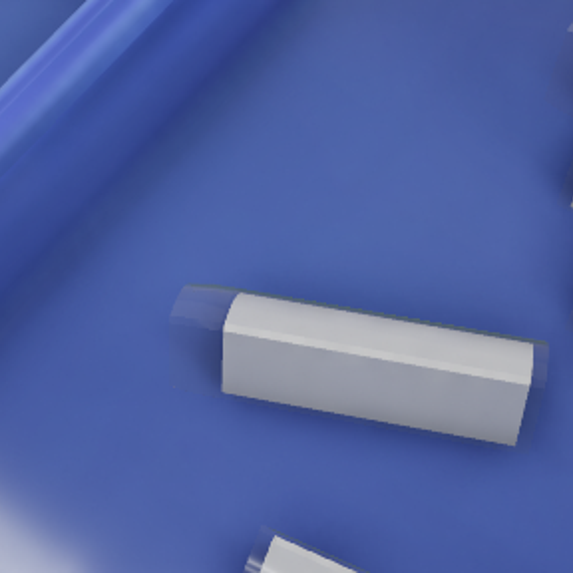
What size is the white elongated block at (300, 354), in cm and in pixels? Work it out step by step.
Actual size ≈ 6.5 cm
Edge pixels: (169, 331), (543, 399)
Apparent size = √((543 - 169)² + (399 - 331)²) = 380 px
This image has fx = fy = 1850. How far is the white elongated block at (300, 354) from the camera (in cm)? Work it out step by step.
Depth = focal length × actual size / apparent size = 1850 × 6.5 / 380 = 31.6 cm
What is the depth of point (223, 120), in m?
0.360
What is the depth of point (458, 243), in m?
0.345
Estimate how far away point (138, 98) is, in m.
0.349
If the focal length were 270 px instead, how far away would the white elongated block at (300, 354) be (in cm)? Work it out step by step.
Depth = focal length × actual size / apparent size = 270 × 6.5 / 380 = 4.6 cm
